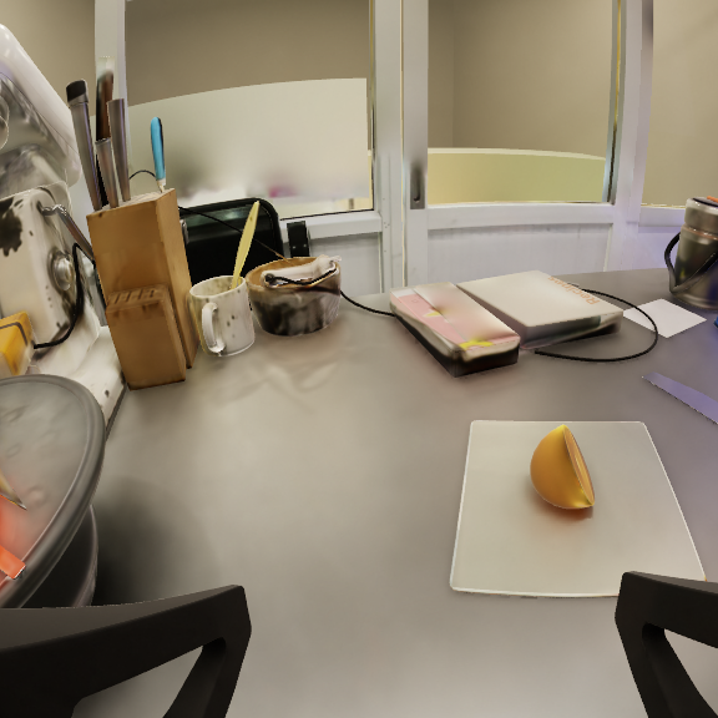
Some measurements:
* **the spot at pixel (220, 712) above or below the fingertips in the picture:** below
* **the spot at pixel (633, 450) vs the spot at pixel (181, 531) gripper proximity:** spot at pixel (181, 531)
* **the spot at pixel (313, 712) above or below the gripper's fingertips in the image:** below
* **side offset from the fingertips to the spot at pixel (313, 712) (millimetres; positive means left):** 70
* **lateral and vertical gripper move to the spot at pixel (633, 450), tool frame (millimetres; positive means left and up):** [-209, -52]
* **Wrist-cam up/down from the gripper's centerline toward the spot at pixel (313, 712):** down
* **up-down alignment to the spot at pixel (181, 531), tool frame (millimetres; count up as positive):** -102
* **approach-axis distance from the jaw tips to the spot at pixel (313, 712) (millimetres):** 110
